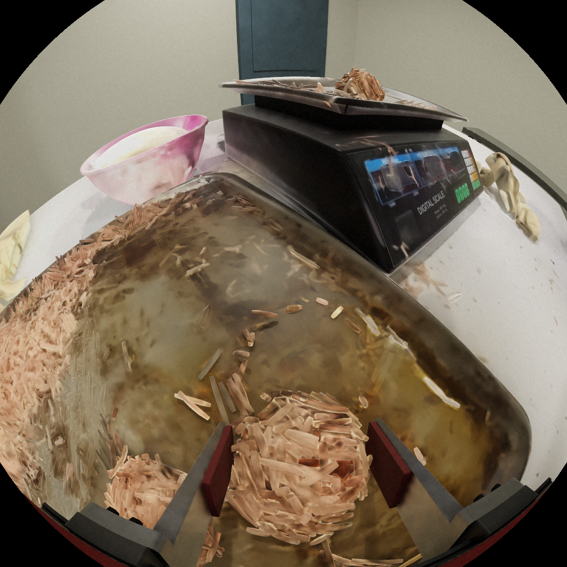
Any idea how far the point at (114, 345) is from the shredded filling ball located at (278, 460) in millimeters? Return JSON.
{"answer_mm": 145}
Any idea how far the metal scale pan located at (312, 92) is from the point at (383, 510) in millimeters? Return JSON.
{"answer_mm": 276}
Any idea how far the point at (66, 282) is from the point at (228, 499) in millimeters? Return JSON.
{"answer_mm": 249}
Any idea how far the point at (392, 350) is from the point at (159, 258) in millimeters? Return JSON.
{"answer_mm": 204}
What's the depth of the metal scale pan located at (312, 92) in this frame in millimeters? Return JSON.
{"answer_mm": 127}
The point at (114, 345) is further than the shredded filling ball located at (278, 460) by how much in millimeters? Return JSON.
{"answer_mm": 69}
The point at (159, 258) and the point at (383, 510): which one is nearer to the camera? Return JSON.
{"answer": "point at (383, 510)"}
